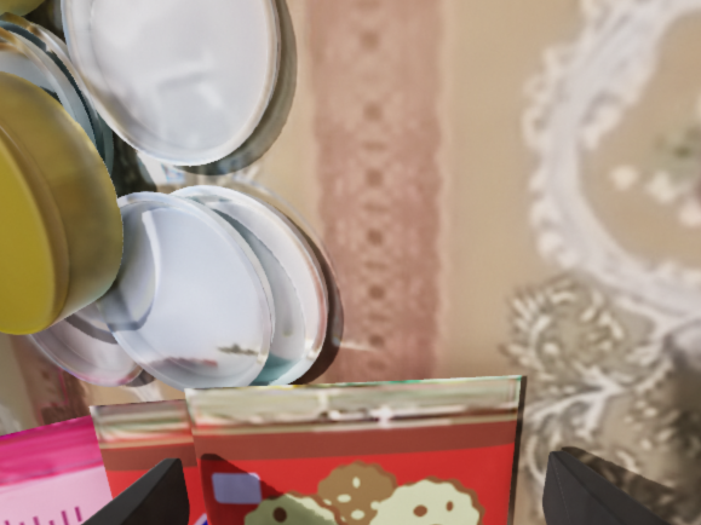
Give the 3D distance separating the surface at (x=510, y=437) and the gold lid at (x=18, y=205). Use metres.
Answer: 0.107
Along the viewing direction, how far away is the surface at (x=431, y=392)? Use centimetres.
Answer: 10.6
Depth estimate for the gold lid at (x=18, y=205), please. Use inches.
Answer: 4.2
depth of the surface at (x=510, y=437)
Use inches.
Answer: 4.3
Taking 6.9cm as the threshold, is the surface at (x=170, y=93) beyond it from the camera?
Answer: Yes
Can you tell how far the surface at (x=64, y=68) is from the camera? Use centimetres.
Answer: 12.3
